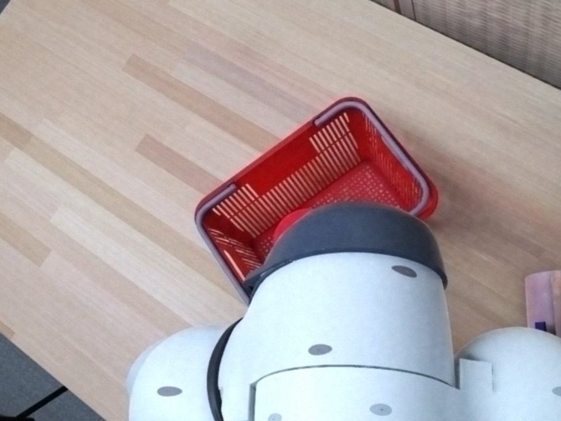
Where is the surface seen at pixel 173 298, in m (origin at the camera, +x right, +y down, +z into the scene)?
(-0.163, 0.133, 1.156)

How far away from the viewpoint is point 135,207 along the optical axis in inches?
47.91

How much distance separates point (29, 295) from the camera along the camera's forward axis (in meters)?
1.222

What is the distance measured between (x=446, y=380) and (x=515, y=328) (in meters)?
0.068

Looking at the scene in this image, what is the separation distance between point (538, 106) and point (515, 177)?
0.367ft

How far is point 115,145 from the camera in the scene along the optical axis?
1259 millimetres

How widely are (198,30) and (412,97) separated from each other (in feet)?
1.254

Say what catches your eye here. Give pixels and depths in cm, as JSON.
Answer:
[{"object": "red basket", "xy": [286, 161], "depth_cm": 104.8}]

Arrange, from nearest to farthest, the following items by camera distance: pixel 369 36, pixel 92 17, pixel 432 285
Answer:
pixel 432 285 < pixel 369 36 < pixel 92 17

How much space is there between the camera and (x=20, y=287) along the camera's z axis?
123.0cm

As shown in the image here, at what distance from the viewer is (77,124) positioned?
1290 mm

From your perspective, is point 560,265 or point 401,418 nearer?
point 401,418

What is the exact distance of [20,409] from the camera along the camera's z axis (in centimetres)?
202.8

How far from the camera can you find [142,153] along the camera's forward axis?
1.242 m

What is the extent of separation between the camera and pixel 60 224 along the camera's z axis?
4.083 feet

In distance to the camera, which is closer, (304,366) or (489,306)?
(304,366)

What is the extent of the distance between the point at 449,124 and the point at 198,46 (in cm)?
43.7

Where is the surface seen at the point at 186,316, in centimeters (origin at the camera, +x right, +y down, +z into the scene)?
(-14.0, 15.9, 114.2)
